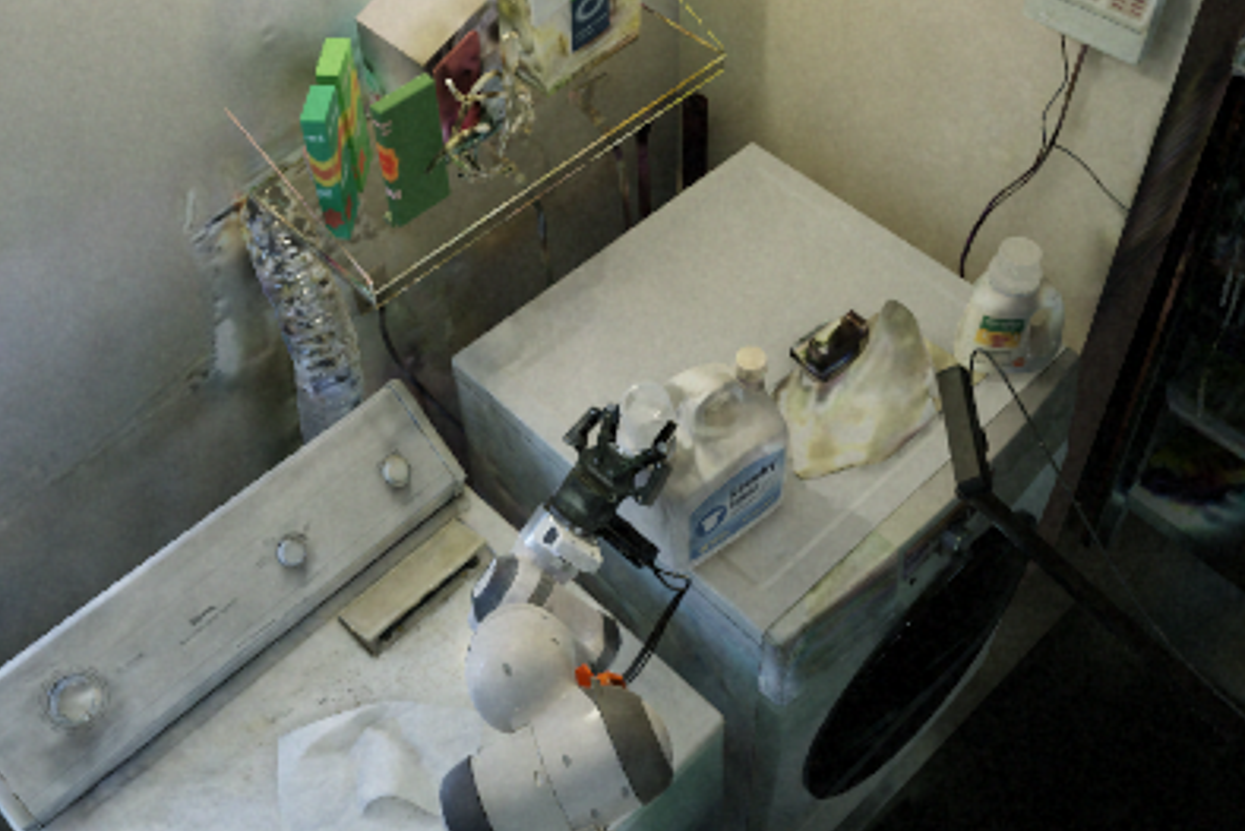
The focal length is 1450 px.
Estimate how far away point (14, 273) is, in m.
1.861
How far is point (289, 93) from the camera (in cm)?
204.0
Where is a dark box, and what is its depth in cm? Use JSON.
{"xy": [835, 349], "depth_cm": 213.5}
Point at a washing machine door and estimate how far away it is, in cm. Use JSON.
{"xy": [946, 611], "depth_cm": 214.4}
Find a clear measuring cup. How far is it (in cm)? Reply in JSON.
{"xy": [655, 409], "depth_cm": 175.6}
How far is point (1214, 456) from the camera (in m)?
2.985
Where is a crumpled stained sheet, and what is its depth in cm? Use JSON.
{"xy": [880, 380], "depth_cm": 210.3}
